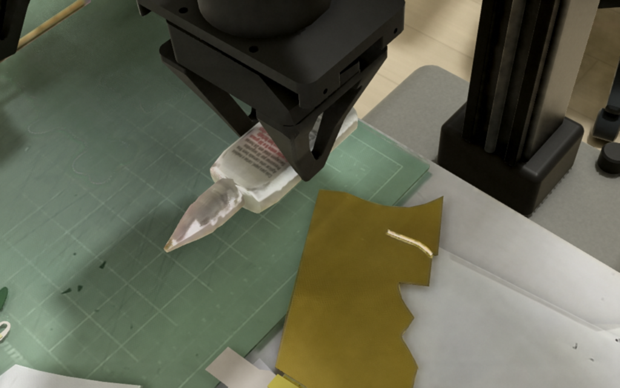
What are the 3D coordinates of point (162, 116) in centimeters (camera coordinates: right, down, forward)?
(-9.1, -4.8, 47.5)

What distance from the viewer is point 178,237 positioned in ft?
1.174

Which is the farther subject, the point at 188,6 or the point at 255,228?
the point at 255,228

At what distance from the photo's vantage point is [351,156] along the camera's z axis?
44.7cm

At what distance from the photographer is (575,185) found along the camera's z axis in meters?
1.098

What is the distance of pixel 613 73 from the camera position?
151.0 centimetres

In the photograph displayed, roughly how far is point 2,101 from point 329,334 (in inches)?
10.55

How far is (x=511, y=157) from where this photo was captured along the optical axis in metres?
1.006

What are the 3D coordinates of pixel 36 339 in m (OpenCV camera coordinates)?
(-0.138, 0.073, 0.386)

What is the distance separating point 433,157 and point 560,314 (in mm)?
776

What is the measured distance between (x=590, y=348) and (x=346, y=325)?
0.384 feet

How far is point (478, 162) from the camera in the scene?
1059 millimetres

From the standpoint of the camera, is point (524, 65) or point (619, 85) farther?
point (619, 85)

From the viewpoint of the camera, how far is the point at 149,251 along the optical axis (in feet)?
1.359

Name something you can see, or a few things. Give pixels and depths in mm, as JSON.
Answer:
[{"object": "gold sheet", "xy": [332, 350], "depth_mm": 372}, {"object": "thin wooden stick", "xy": [65, 14], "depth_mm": 485}]

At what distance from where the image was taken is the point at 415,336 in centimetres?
37.6

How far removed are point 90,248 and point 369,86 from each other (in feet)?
3.791

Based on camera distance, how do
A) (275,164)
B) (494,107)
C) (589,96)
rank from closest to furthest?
(275,164) → (494,107) → (589,96)
